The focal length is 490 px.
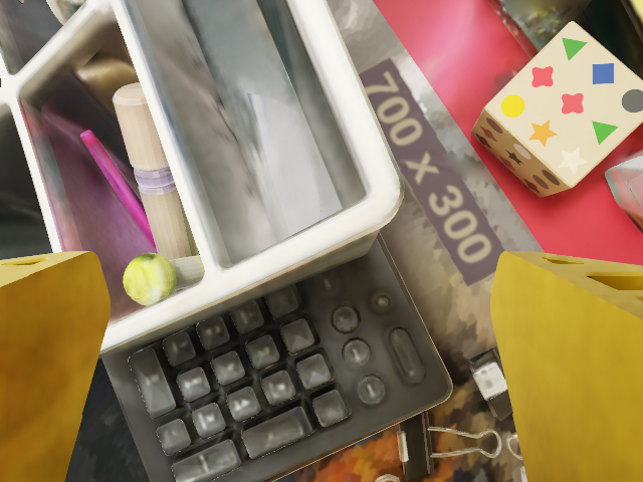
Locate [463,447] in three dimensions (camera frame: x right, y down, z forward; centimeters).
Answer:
(7.6, 11.1, 26.3)

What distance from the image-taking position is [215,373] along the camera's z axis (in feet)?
0.809

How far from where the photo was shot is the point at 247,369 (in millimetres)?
249

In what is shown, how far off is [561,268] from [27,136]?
17.0cm

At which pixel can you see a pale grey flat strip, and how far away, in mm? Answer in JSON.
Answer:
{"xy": [281, 131], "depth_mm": 253}

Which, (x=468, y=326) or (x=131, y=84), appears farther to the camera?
(x=468, y=326)

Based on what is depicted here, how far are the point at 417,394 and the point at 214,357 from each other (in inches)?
4.11

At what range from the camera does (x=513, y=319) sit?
0.278 ft

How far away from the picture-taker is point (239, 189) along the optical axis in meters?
0.201

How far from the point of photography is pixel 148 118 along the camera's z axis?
17.2 centimetres

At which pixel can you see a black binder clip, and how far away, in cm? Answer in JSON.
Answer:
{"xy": [409, 441], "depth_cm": 25.4}

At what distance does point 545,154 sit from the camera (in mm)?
224

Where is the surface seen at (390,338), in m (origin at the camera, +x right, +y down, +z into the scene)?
(0.035, 0.050, 0.250)

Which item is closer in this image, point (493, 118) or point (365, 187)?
point (365, 187)

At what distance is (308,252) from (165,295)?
0.281ft

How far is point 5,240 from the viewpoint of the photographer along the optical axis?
0.213 meters

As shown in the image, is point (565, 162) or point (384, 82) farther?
point (384, 82)

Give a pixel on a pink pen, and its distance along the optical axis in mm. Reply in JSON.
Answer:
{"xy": [117, 175], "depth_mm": 206}

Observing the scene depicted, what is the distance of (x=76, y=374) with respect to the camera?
3.26 inches

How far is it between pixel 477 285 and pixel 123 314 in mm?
185
